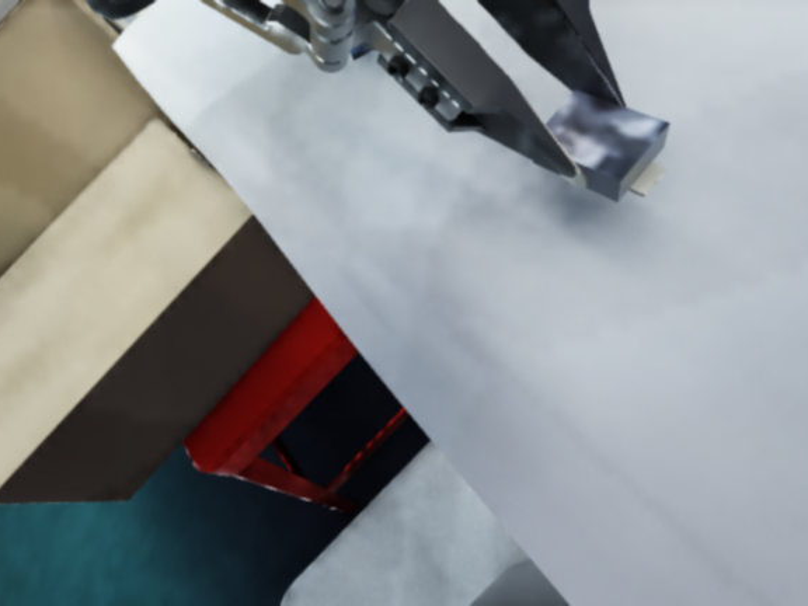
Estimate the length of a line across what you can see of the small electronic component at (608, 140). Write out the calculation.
Physical size ≈ 2.2 cm
Edges: (590, 190), (621, 105)
Apparent size = √((621 - 590)² + (190 - 105)²) = 90 px
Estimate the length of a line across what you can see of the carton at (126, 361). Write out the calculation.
Physical size ≈ 30.4 cm
Edges: (18, 259), (194, 426)
Apparent size = √((194 - 18)² + (426 - 259)²) = 243 px
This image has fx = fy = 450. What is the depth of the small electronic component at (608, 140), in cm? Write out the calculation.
Distance = focal length · physical size / apparent size = 450 · 2.2 / 90 = 11.0 cm
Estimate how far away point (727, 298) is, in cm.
12.2
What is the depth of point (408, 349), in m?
0.150
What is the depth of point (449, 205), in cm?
16.4
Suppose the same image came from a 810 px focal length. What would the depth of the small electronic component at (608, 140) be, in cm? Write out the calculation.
Distance = focal length · physical size / apparent size = 810 · 2.2 / 90 = 19.8 cm
